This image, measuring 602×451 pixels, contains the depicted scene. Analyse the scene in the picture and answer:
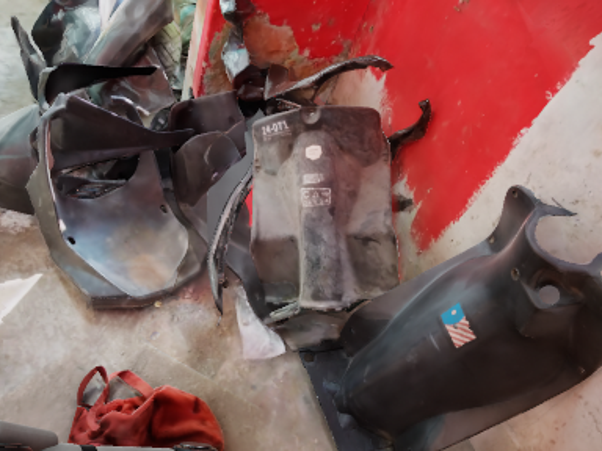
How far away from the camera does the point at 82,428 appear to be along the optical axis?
3.051 feet

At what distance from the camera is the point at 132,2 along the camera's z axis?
53.20 inches

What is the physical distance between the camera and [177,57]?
4.926ft

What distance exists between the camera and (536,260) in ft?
2.610

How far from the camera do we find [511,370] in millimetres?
938

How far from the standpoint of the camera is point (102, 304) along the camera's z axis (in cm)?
111.1

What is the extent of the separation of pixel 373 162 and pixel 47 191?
2.261ft

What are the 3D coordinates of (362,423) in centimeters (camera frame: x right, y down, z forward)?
(12.6, 40.3, 109.9)

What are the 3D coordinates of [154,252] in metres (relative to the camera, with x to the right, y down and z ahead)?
(-0.334, 0.062, 1.219)

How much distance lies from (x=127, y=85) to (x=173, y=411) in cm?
84.5

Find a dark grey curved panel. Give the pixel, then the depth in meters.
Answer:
(500, 360), 0.935 meters

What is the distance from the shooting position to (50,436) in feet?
2.114

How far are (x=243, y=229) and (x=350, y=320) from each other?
0.325 meters

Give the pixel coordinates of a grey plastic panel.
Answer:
(347, 196)

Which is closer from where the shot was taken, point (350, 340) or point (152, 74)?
point (350, 340)

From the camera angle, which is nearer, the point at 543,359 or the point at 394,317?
the point at 543,359

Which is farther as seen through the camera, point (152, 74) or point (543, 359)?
point (152, 74)

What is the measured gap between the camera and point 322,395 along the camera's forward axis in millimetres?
1113

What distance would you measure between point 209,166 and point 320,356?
511 millimetres
